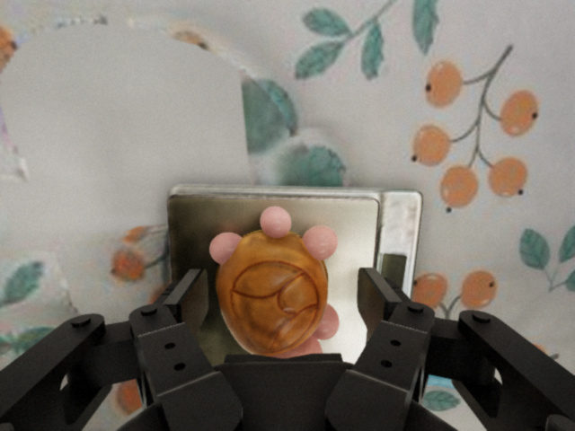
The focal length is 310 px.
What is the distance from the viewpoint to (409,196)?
154 mm

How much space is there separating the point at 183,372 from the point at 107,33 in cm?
15.1

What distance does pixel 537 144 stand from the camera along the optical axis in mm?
159

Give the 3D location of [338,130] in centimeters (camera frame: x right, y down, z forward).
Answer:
(2.5, -4.2, 15.4)

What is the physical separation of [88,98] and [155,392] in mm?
142

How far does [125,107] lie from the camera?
148mm

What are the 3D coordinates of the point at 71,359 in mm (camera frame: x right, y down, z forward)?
(-57, 38, 82)

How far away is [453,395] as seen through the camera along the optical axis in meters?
0.191

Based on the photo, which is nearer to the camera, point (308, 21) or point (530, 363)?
point (530, 363)

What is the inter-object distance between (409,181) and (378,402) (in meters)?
0.126

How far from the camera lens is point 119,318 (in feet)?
0.564

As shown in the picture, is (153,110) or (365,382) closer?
(365,382)

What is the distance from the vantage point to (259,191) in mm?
149

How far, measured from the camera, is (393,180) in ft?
0.527

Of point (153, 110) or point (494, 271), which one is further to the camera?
point (494, 271)

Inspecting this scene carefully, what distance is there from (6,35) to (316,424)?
0.197m

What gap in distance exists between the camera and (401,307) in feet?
0.342
